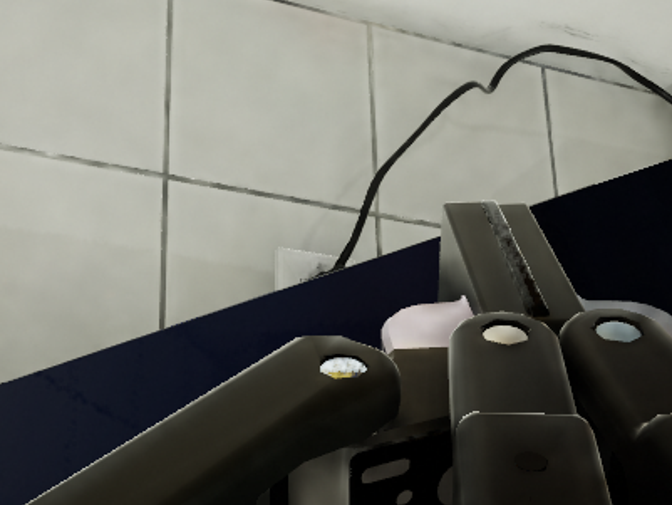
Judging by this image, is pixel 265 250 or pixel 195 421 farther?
pixel 265 250

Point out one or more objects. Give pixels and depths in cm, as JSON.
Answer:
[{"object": "black power cord", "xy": [357, 232], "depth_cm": 98.7}]

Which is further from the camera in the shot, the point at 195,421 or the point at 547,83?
the point at 547,83

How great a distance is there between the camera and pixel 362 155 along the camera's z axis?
3.608ft

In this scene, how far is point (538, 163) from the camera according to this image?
1.195 metres

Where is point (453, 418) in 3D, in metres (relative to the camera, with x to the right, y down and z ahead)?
(0.011, 0.016, 0.117)

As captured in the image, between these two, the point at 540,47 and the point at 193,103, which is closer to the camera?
the point at 193,103

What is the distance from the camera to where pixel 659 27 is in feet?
3.907

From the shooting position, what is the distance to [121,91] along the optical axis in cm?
100.5

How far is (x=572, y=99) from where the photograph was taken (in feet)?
4.092

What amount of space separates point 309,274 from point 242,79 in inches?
7.43

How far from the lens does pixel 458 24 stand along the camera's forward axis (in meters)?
1.171

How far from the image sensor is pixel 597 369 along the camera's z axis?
12.3cm

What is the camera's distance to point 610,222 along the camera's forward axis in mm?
175

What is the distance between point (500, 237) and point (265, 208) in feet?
2.879

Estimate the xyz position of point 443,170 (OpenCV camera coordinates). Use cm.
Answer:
(10.1, -7.7, 113.7)

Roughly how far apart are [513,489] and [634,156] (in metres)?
1.203

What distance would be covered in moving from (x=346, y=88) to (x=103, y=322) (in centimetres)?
34.1
